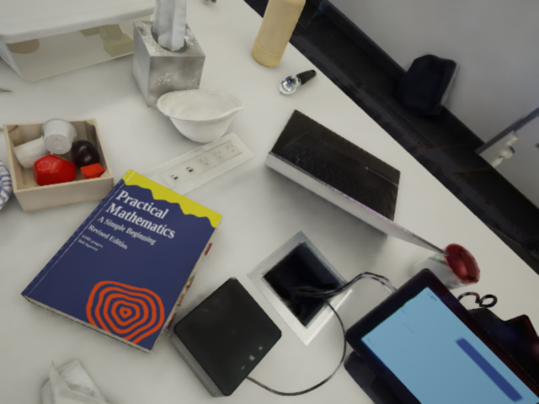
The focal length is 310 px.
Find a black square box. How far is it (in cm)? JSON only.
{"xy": [222, 330], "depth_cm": 44.2}
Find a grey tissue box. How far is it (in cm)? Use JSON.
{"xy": [160, 48], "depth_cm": 60.2}
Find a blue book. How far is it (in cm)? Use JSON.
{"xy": [120, 275], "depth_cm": 45.3}
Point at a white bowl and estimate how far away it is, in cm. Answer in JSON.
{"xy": [184, 109], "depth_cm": 71.2}
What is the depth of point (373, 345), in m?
0.51
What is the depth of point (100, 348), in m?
0.44
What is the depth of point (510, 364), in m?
0.45
